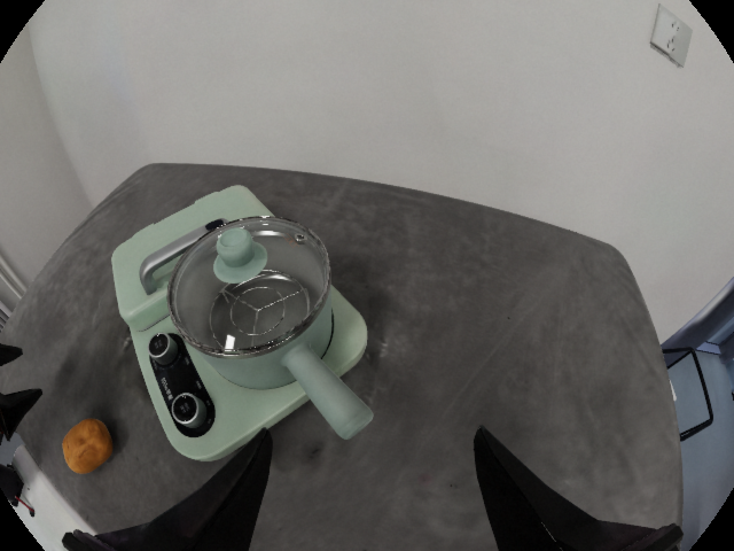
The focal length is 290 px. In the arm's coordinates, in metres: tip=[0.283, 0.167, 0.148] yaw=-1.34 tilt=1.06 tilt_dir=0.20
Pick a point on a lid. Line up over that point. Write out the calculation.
Lid: pixel (254, 309)
Going straight down, the gripper lands at: (359, 465)
Error right in the image ≈ -0.086 m
Error up in the image ≈ 0.099 m
Image right, in the arm's axes = (cos(yaw), sin(yaw)) = (cos(-1.34), sin(-1.34)) = (0.229, -0.973)
Image up, in the arm's axes = (-sin(yaw), cos(yaw)) = (0.973, 0.229)
Move = error right * image right + error up * image up = -0.086 * (0.229, -0.973) + 0.099 * (0.973, 0.229) = (0.077, 0.106) m
Goal = tip + move = (0.283, 0.167) + (0.077, 0.106) = (0.360, 0.273) m
Length of the move = sqrt(0.077^2 + 0.106^2) = 0.131 m
Lined up already (within 0.02 m)? 0.131 >= 0.02, so no
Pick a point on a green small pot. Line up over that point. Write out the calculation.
Green small pot: pixel (270, 371)
Going straight down, the gripper lands at: (359, 465)
Error right in the image ≈ -0.081 m
Error up in the image ≈ 0.071 m
Image right, in the arm's axes = (cos(yaw), sin(yaw)) = (cos(-1.34), sin(-1.34)) = (0.229, -0.973)
Image up, in the arm's axes = (-sin(yaw), cos(yaw)) = (0.973, 0.229)
Move = error right * image right + error up * image up = -0.081 * (0.229, -0.973) + 0.071 * (0.973, 0.229) = (0.051, 0.095) m
Goal = tip + move = (0.283, 0.167) + (0.051, 0.095) = (0.334, 0.262) m
Length of the move = sqrt(0.051^2 + 0.095^2) = 0.108 m
Lined up already (within 0.02 m)? 0.108 >= 0.02, so no
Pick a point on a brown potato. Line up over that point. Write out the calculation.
Brown potato: pixel (91, 454)
Going straight down, the gripper lands at: (359, 465)
Error right in the image ≈ -0.327 m
Error up in the image ≈ -0.059 m, ignoring height (the point only appears above the landing spot because of the viewpoint)
Image right, in the arm's axes = (cos(yaw), sin(yaw)) = (cos(-1.34), sin(-1.34)) = (0.229, -0.973)
Image up, in the arm's axes = (-sin(yaw), cos(yaw)) = (0.973, 0.229)
Move = error right * image right + error up * image up = -0.327 * (0.229, -0.973) + (-0.059) * (0.973, 0.229) = (-0.132, 0.305) m
Goal = tip + move = (0.283, 0.167) + (-0.132, 0.305) = (0.151, 0.472) m
Length of the move = sqrt((-0.132)^2 + 0.305^2) = 0.332 m
Lined up already (within 0.02 m)? 0.332 >= 0.02, so no
